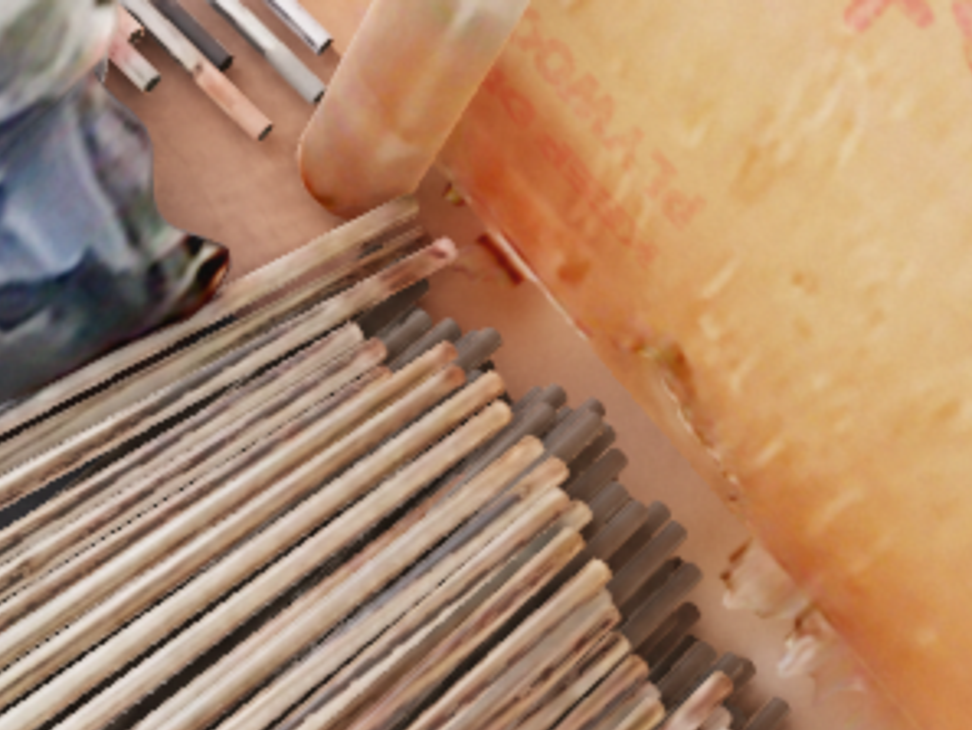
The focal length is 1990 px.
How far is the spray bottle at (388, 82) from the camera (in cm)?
98.0
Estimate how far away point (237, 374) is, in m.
0.972
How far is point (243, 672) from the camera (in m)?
0.859
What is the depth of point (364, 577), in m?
0.894
